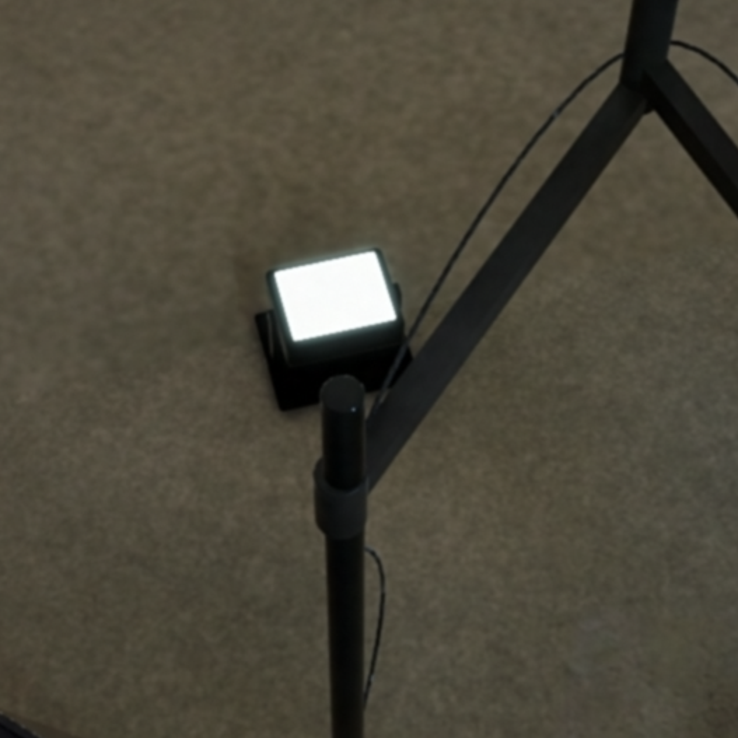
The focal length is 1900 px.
Tell me the distance from the viewpoint to the spot at pixel x=500, y=290.
A) 1.30 meters B) 0.61 meters C) 0.29 meters
A
Is the spot at pixel x=735, y=151 out past 1 meter from the camera?
A) No B) Yes
B
What is the true 3D distance from the spot at pixel x=439, y=363 to the spot at pixel x=500, y=290?
A) 0.07 meters B) 0.03 meters C) 0.15 meters
A
what is distance between the spot at pixel x=597, y=174 and the spot at pixel x=735, y=151
A) 0.05 meters B) 0.10 meters
B
What's the straight distance from the spot at pixel x=642, y=77 over to the spot at pixel x=545, y=217?
A) 0.21 meters B) 0.14 meters
B
What depth does the camera see the spot at pixel x=545, y=217 at?
A) 12.27 meters B) 1.34 meters C) 2.80 meters D) 5.86 meters
B
Need depth of the spot at pixel x=642, y=77 from the camera.
A) 0.55 meters B) 2.19 meters C) 0.87 meters D) 1.38 meters
D
Tell me the distance from the viewpoint to the spot at pixel x=597, y=174.
A) 1.38 meters B) 0.66 meters
A
